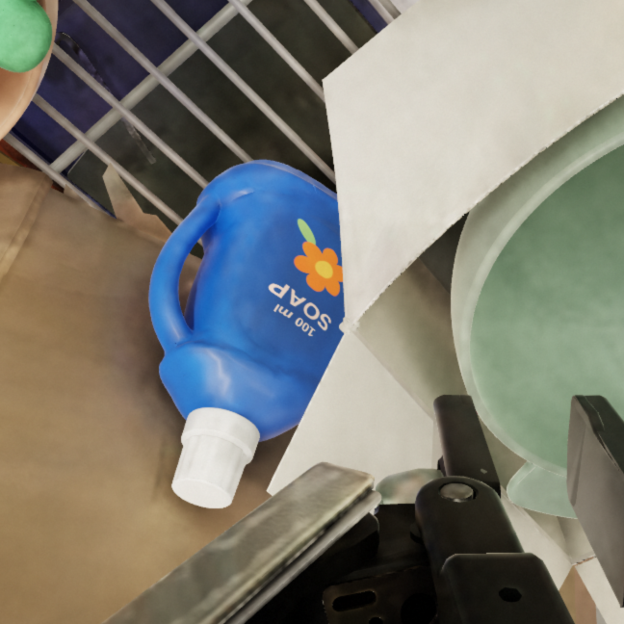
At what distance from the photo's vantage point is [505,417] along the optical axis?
0.232 meters

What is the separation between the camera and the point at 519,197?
0.183 metres

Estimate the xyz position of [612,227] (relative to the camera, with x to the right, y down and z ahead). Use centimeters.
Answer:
(8.9, -2.5, 24.6)

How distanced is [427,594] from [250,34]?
601mm

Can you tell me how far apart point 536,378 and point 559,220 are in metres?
0.048

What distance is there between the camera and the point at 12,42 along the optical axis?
0.218 meters

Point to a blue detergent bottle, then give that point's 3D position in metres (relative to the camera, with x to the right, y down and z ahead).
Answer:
[263,281], at (-0.016, -0.010, 0.281)

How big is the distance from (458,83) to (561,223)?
2.10 inches

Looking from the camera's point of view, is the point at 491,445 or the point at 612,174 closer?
the point at 612,174

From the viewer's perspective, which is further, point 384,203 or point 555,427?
point 555,427

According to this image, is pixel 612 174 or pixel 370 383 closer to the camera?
pixel 370 383

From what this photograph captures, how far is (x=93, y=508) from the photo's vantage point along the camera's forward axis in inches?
10.17

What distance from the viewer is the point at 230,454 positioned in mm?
262

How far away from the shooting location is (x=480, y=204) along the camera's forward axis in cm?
20.2

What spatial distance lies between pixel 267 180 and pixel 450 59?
88 mm

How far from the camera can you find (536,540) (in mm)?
257

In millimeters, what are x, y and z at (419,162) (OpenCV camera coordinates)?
(28, -38, 215)

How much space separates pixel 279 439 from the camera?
1.048 feet
